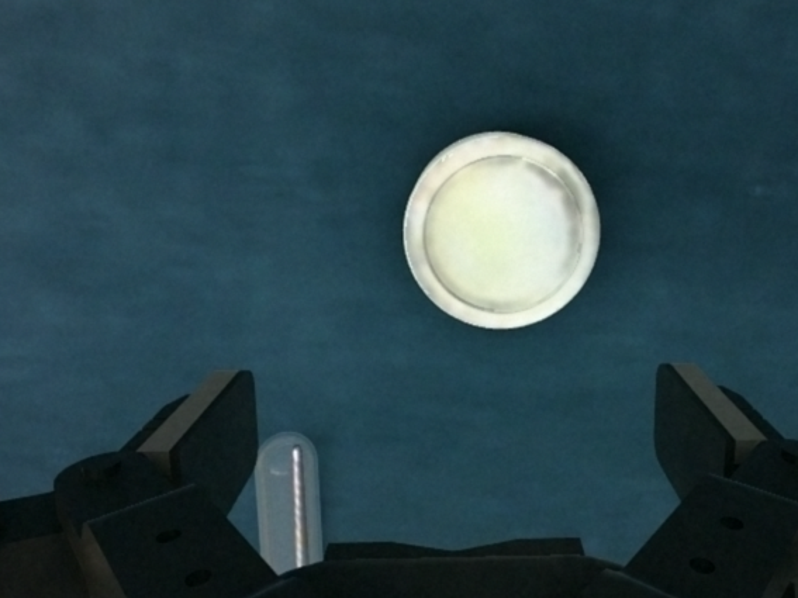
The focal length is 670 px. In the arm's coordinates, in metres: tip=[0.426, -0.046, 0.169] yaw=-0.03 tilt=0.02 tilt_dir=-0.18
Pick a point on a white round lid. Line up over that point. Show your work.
White round lid: pixel (518, 204)
Going straight down, the gripper lands at: (454, 294)
Error right in the picture ≈ 0.020 m
Error up in the picture ≈ 0.036 m
Picture right, in the arm's axes = (cos(yaw), sin(yaw)) = (cos(-0.03), sin(-0.03)) = (1.000, -0.030)
Picture up, in the arm's axes = (-sin(yaw), cos(yaw)) = (0.030, 1.000)
Move = error right × picture right + error up × picture up = 0.020 × (1.000, -0.030) + 0.036 × (0.030, 1.000) = (0.021, 0.035) m
Goal = tip + move = (0.426, -0.046) + (0.021, 0.035) = (0.447, -0.011) m
Distance to move = √(0.021² + 0.035²) = 0.041 m
Lined up before the move (within 0.02 m)? 0.041 ≥ 0.02, so no
